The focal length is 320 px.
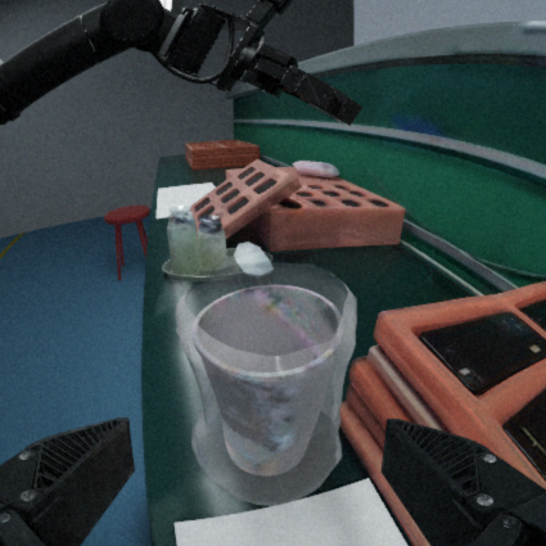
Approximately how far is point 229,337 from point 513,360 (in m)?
0.248

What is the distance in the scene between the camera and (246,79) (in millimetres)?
330

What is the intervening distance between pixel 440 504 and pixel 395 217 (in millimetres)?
698

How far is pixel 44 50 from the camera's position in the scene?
0.781 ft

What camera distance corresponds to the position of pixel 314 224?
66.0cm

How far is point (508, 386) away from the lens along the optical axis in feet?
0.614

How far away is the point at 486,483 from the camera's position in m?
0.060

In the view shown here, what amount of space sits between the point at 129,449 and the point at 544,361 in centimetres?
33.5

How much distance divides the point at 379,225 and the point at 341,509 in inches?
23.67

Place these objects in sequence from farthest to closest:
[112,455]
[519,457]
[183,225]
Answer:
[183,225] → [519,457] → [112,455]

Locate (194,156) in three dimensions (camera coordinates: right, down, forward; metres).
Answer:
(-0.411, -0.628, 1.599)

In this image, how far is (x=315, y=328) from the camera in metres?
0.250

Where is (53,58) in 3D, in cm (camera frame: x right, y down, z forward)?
(-24.5, -25.3, 24.8)

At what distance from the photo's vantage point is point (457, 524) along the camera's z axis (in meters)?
0.054

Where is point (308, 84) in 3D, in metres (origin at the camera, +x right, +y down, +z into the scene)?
(0.038, -0.194, 0.289)

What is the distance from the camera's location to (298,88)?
29.2cm

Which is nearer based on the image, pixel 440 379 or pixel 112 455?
pixel 112 455

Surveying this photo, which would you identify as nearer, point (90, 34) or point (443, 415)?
point (443, 415)

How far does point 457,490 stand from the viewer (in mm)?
61

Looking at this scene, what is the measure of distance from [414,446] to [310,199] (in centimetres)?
66.2

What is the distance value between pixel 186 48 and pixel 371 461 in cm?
49.3

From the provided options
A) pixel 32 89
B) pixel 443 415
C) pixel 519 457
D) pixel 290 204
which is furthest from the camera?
pixel 290 204

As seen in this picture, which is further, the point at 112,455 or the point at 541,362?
the point at 541,362
